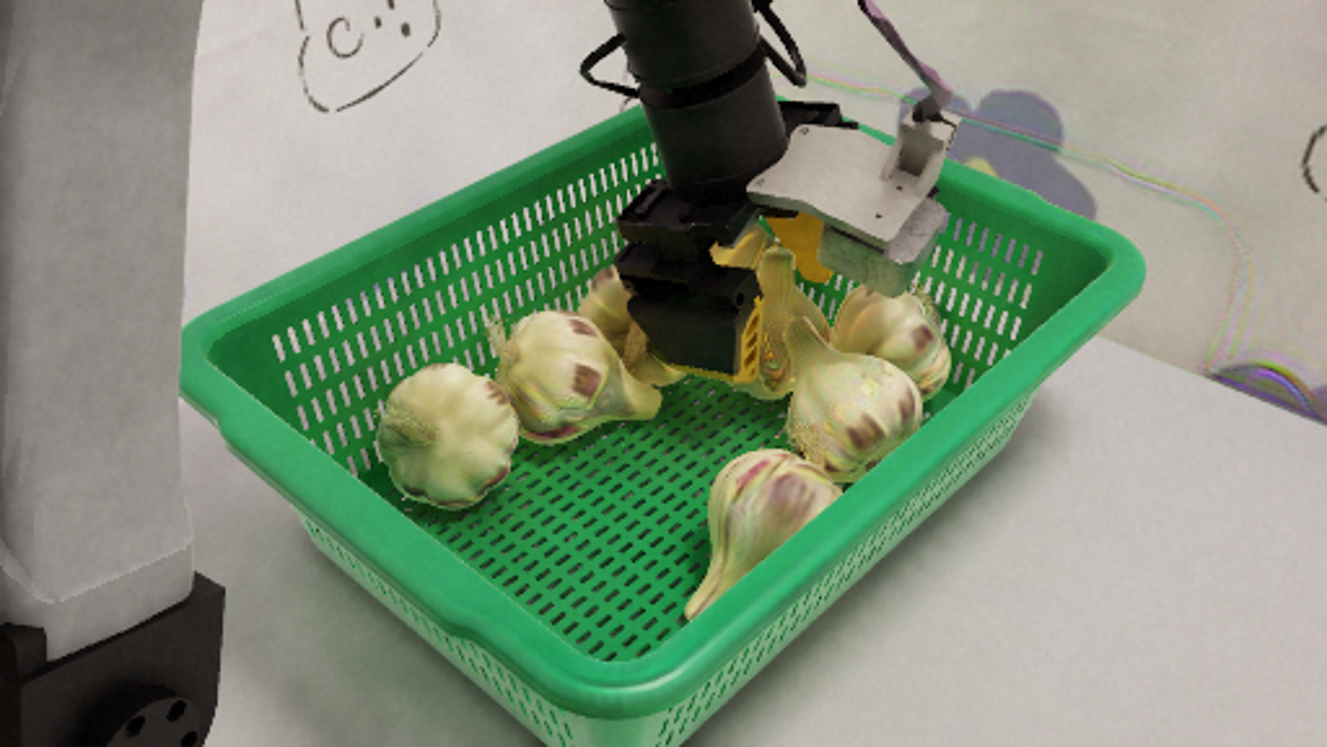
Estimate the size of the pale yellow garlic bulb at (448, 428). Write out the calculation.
Actual span: about 6.1 cm
Edges: (429, 502), (465, 368)
Span in the image = sqrt((465 - 429)^2 + (502 - 368)^2) = 139 px
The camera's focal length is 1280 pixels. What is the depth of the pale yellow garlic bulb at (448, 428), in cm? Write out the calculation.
Distance = focal length * actual span / span in the image = 1280 * 6.1 / 139 = 56.2 cm
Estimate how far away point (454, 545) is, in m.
0.56
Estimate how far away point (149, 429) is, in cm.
32.4
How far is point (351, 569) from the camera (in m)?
0.55
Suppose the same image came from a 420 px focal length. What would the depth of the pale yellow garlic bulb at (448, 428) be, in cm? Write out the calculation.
Distance = focal length * actual span / span in the image = 420 * 6.1 / 139 = 18.4 cm
